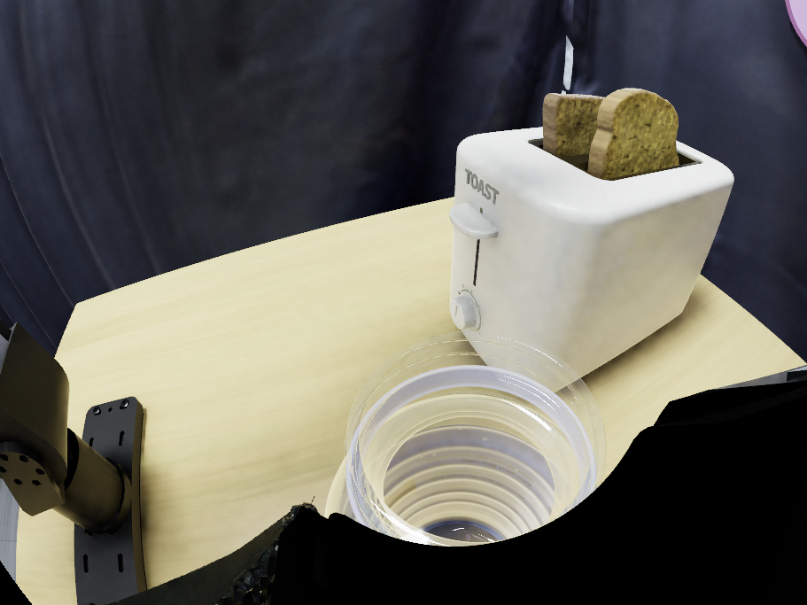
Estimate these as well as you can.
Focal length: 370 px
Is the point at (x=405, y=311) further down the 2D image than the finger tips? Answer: no
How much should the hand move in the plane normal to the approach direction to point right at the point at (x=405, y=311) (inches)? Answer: left by 2.0 in, down by 1.1 in
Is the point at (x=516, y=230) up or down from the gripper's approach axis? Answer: up
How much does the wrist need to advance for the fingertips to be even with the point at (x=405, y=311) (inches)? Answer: 10.5 in
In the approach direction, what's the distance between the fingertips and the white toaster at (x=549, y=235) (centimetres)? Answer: 11.8 cm
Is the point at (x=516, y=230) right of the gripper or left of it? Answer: right
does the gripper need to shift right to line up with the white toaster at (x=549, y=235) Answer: yes
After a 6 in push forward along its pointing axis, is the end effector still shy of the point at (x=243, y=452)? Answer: no
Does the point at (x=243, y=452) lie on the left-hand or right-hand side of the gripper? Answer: left
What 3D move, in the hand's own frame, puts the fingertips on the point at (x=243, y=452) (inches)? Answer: left by 6.4 in, down by 3.7 in, forward by 4.6 in
